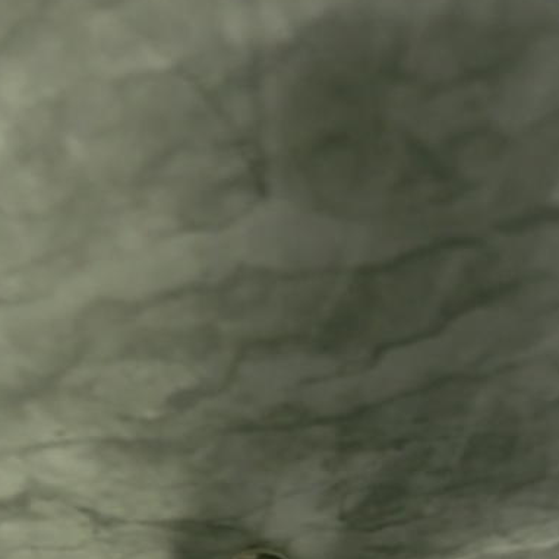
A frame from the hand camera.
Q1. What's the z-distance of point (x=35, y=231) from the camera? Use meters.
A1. Roughly 0.100 meters.

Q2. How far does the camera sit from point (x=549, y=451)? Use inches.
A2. Roughly 4.9 inches.

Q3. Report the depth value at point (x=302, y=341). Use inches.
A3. Roughly 4.4 inches.

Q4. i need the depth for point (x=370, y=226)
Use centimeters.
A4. Roughly 10.0 centimeters.

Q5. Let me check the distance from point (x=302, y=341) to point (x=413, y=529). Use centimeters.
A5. Roughly 4.8 centimeters.

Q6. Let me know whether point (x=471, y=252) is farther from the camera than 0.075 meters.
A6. Yes.

